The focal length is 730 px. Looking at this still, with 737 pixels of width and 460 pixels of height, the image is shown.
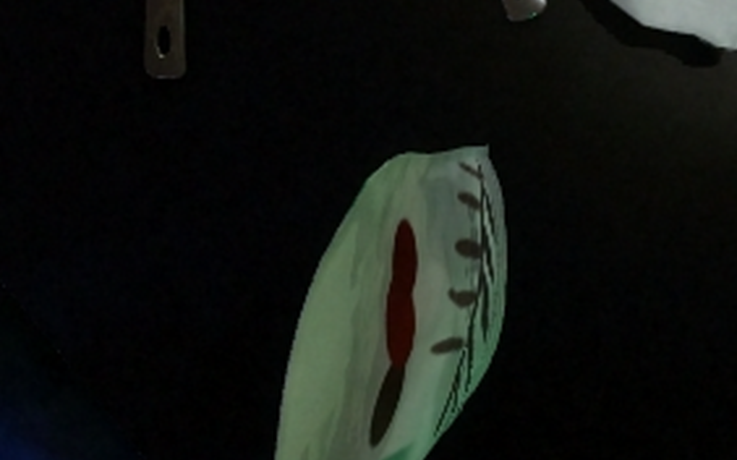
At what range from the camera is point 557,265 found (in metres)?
0.339

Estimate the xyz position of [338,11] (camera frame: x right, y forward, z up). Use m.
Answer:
(-0.010, 0.342, 0.100)

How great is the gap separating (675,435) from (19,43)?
0.361 m

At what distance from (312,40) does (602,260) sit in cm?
17.0

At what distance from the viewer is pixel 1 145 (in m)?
0.383

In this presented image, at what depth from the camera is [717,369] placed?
1.084 ft

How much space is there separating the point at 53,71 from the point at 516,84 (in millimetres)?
214

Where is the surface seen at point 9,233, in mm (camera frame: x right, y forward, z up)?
(-163, 389, -1)

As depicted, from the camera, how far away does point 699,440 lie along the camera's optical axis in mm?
337

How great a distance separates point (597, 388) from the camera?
344 mm

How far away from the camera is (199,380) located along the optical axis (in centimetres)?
38.2

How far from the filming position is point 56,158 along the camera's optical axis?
378 millimetres

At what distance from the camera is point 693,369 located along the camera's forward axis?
33.3 cm
